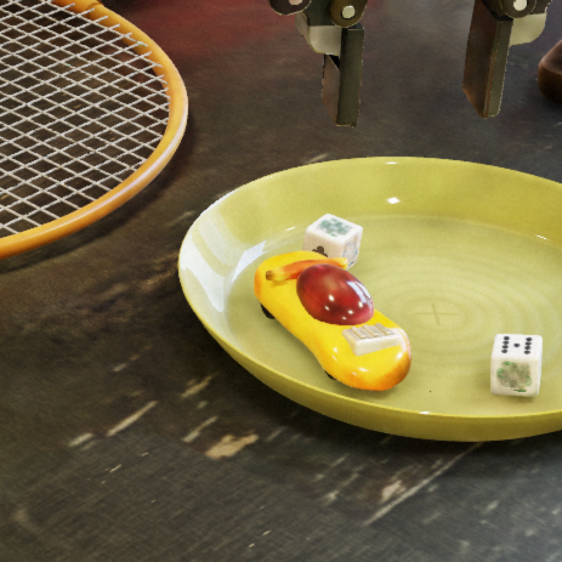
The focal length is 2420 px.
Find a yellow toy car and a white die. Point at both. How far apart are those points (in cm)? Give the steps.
Yellow toy car: pixel (384, 355), depth ≈ 81.5 cm
White die: pixel (522, 353), depth ≈ 81.2 cm
Offset across the image ≈ 4.6 cm
Depth offset = 81.5 − 81.2 = 0.3 cm
Straight-line distance = √(offset across the image² + depth offset²) = √(4.6² + 0.3²) = 4.6 cm
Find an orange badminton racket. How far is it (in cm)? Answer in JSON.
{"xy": [37, 236], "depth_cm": 88.0}
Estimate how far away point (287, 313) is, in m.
0.836
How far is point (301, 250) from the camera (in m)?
0.883
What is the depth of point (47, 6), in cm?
108.7
